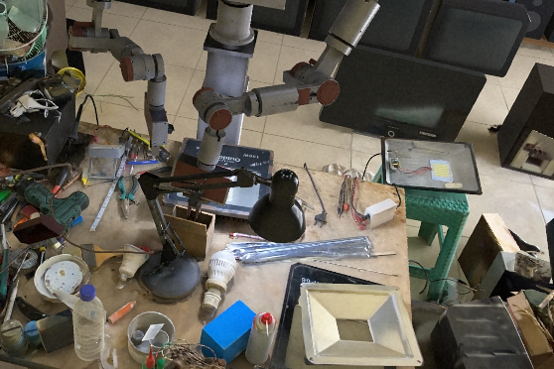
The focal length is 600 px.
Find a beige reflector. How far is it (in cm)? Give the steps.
Position in the image: (324, 340)
Edge pixels: (301, 324), (412, 324)
Size in the image = 412 - 301 = 111 px
Actual size ≈ 27.2 cm
Distance from the camera = focal length · actual size / size in the image = 600 · 27.2 / 111 = 147.0 cm
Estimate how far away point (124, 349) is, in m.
1.363
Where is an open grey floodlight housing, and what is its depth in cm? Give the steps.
Position in the image: (457, 162)
Edge pixels: (382, 162), (477, 169)
Size in the image = √((477 - 382)² + (169 - 162)²) = 95 px
Actual size ≈ 34.6 cm
Distance from the camera = focal length · actual size / size in the image = 600 · 34.6 / 95 = 218.5 cm
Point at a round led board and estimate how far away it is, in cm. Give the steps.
Position in the image: (61, 276)
Edge pixels: (44, 277), (82, 277)
Size in the image = 82 - 44 = 38 px
Actual size ≈ 9.0 cm
Distance from the camera = focal length · actual size / size in the image = 600 · 9.0 / 38 = 142.1 cm
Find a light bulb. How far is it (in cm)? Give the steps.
Position in the image: (220, 274)
Edge pixels: (216, 310), (224, 251)
Size in the image = √((224 - 216)² + (310 - 251)²) = 60 px
Actual size ≈ 15.2 cm
Distance from the camera = focal length · actual size / size in the image = 600 · 15.2 / 60 = 152.0 cm
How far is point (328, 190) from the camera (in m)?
1.852
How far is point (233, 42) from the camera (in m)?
1.762
